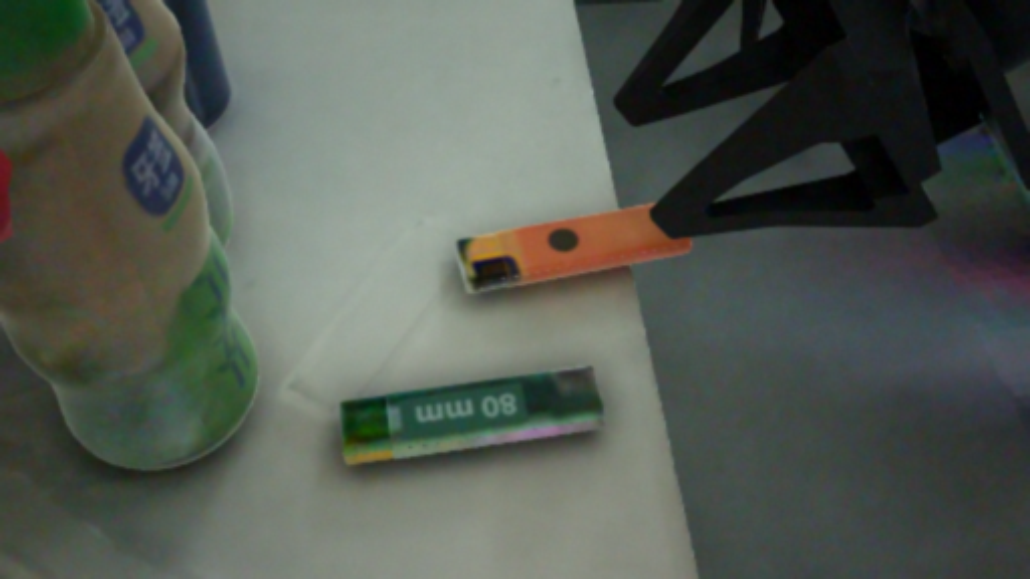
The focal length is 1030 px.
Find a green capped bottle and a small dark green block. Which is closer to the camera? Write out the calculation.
Green capped bottle: pixel (111, 262), depth ≈ 24.0 cm
Small dark green block: pixel (534, 413), depth ≈ 31.4 cm
Comparison: 24.0 < 31.4
Closer: green capped bottle
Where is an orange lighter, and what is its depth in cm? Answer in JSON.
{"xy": [479, 252], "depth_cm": 35.5}
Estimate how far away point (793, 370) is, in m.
0.415
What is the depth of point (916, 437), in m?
0.396
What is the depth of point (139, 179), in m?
0.238
